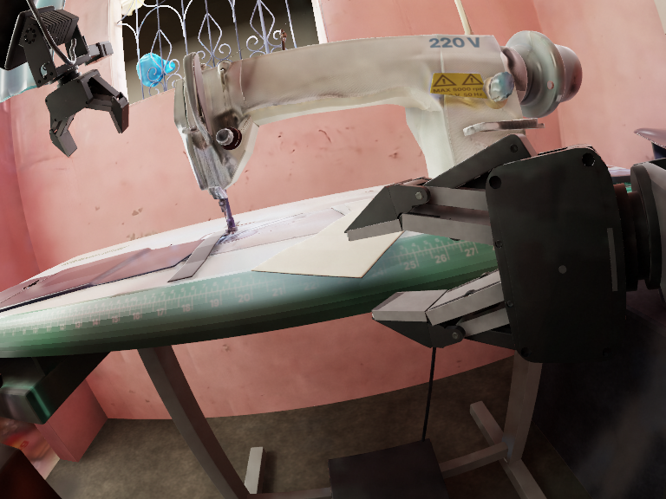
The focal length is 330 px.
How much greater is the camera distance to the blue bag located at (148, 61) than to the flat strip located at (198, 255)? 49.1cm
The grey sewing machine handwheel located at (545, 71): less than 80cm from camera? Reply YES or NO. YES
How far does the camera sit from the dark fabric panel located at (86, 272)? 36.6cm
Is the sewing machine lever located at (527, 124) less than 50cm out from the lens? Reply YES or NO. YES
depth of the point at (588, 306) 8.7cm
